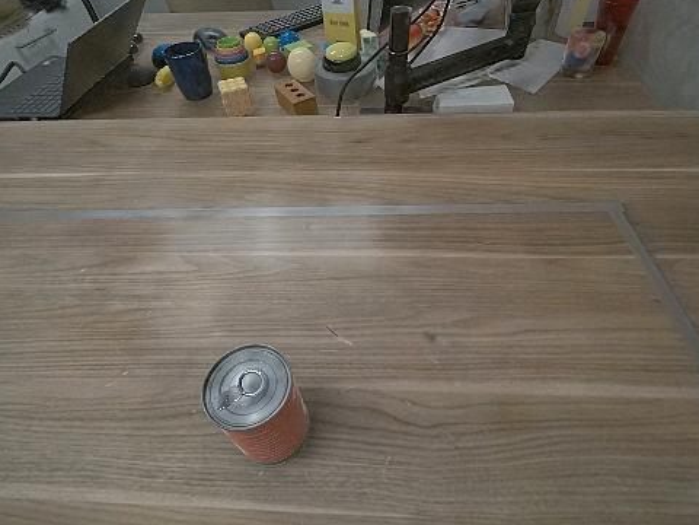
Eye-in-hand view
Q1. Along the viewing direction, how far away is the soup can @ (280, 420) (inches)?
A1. The camera is 11.7 in from the soup can @ (280, 420).

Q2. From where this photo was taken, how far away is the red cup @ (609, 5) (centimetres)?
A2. That's 82.0 cm.

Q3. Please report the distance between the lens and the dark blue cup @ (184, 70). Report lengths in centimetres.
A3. Somewhere near 86.3 cm.

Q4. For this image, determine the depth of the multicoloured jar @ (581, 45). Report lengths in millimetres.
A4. Roughly 825 mm from the viewpoint.

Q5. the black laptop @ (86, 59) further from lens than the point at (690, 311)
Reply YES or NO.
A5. YES.

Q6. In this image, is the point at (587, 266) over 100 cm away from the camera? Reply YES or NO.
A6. NO.

